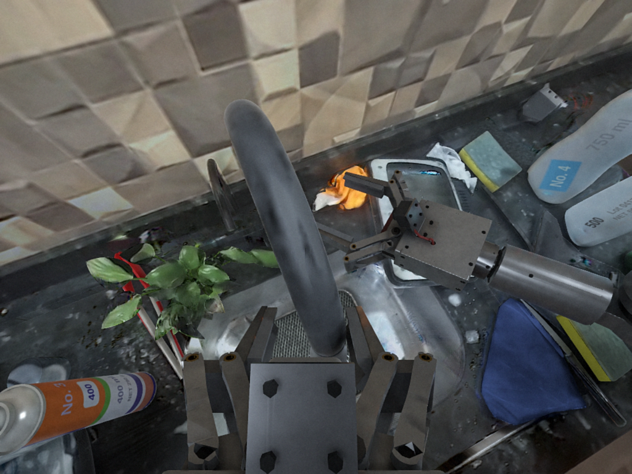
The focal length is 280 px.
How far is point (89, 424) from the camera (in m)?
0.331
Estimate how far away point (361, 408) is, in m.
0.105
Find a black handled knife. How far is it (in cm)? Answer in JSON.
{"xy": [611, 411], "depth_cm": 41.6}
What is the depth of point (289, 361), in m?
0.082
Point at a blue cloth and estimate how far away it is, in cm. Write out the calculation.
Pixel: (516, 366)
Endpoints: (481, 383), (559, 347)
Size in the image = sqrt((559 - 481)**2 + (383 - 347)**2) = 86 px
Real size ~ 14.1 cm
Depth = focal length * real size / size in the image = 280 * 14.1 / 86 = 45.9 cm
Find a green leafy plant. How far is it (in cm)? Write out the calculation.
Pixel: (188, 286)
Endpoints: (180, 332), (183, 245)
Size in the image = sqrt((183 - 180)**2 + (332 - 245)**2) = 87 px
Real size ~ 12.6 cm
Depth = focal length * real size / size in the image = 280 * 12.6 / 87 = 40.6 cm
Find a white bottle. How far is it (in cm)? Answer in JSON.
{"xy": [557, 179], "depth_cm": 52.3}
